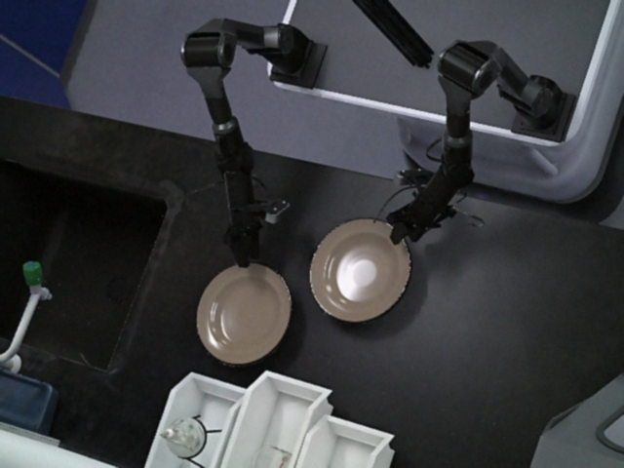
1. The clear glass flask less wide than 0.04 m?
no
